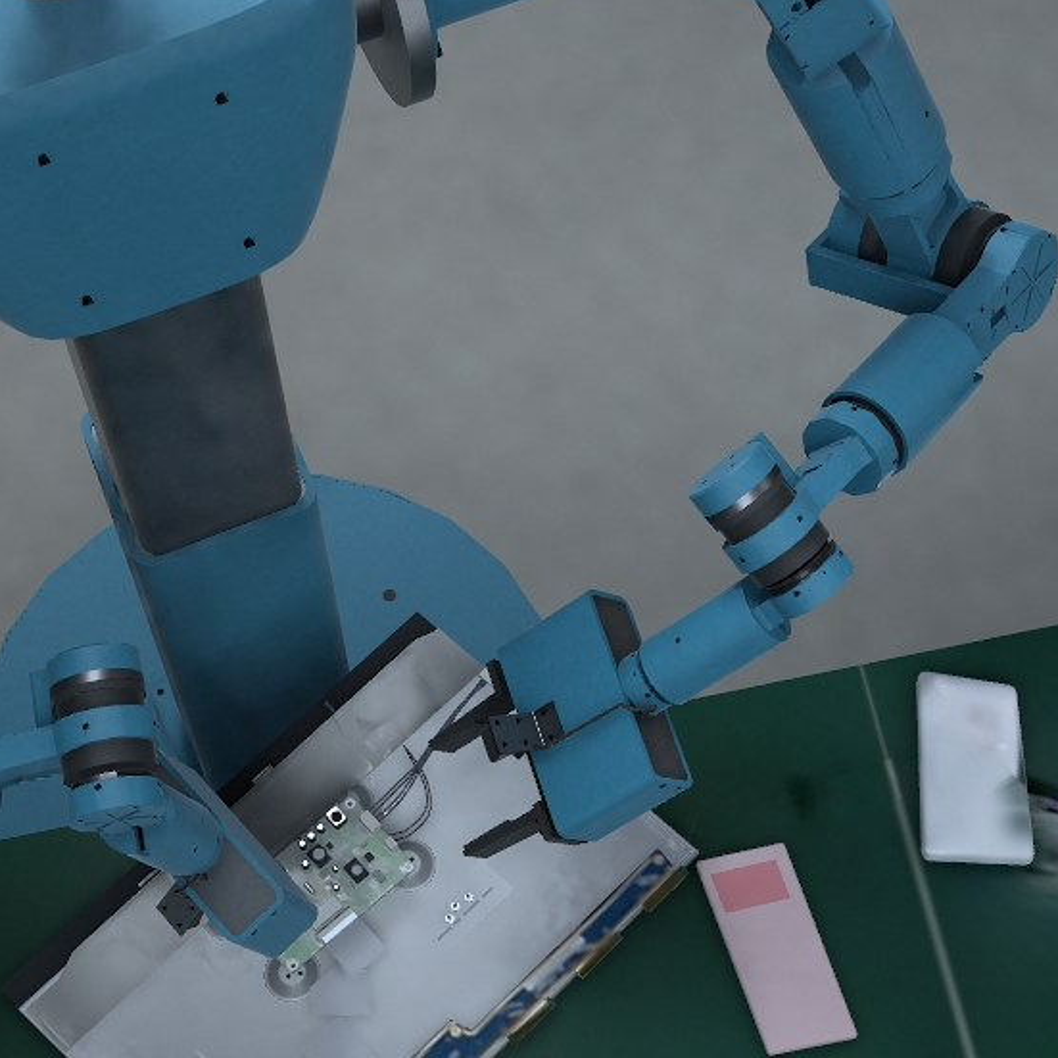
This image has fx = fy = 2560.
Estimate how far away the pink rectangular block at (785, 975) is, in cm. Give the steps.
Actual size ≈ 14.9 cm
Edges: (738, 852), (813, 1046)
Size in the image = sqrt((813 - 738)^2 + (1046 - 852)^2) = 208 px
Distance = focal length * actual size / size in the image = 2560 * 14.9 / 208 = 183.4 cm
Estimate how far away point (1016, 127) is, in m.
3.051
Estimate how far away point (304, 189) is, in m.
1.484
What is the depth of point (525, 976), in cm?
180.7
